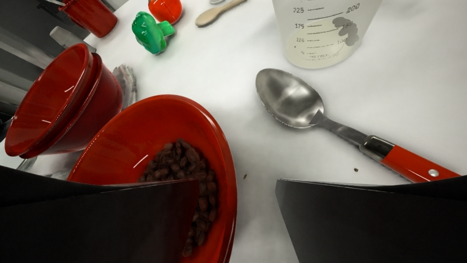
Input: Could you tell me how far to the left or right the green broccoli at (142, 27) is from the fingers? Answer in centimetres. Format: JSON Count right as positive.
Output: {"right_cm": -13.8}
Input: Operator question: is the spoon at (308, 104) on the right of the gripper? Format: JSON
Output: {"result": true}
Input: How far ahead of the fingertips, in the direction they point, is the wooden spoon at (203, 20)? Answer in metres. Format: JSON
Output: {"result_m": 0.231}
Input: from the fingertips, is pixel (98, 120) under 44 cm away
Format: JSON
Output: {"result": true}
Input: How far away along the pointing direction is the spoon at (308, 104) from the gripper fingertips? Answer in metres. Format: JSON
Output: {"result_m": 0.059}
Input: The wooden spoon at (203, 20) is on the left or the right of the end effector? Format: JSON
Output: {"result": "left"}
